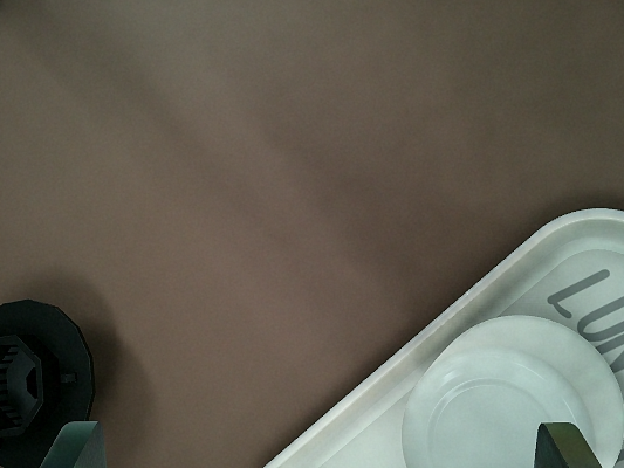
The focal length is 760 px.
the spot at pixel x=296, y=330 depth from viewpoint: 34.4 cm
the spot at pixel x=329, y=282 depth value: 34.0 cm
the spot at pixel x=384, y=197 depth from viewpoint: 33.5 cm
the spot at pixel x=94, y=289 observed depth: 38.6 cm
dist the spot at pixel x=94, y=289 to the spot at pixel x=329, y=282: 12.6 cm
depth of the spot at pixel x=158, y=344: 36.9 cm
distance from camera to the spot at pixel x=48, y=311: 35.8 cm
